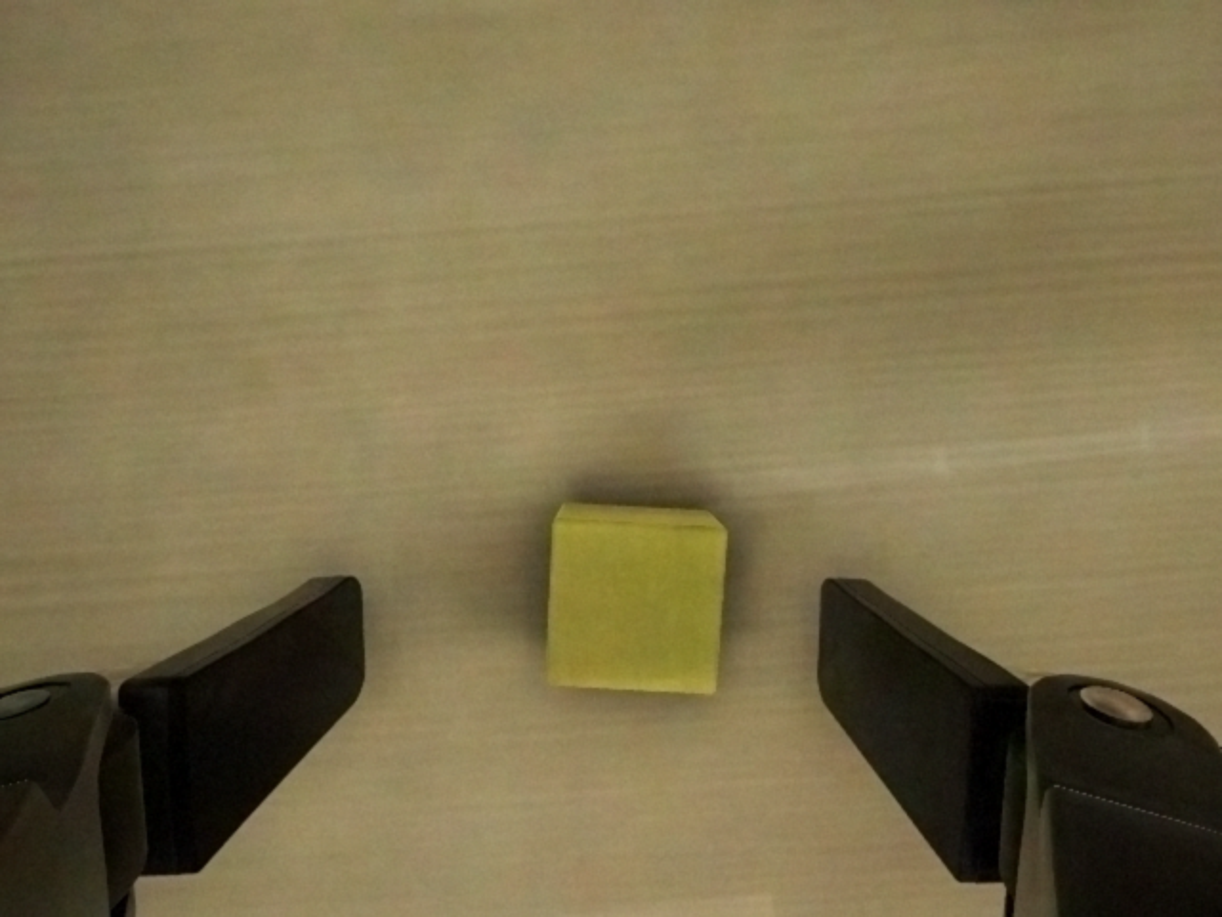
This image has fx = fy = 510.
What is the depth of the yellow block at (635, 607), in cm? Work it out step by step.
Real span: about 3.3 cm
Endpoints: (631, 689), (641, 506)
Span in pixels = sqrt((641 - 631)^2 + (689 - 506)^2) = 183 px
Distance = focal length * real span / span in pixels = 510 * 3.3 / 183 = 9.2 cm
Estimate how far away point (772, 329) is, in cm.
10.2
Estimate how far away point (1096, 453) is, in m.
0.104
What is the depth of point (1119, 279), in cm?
10.1
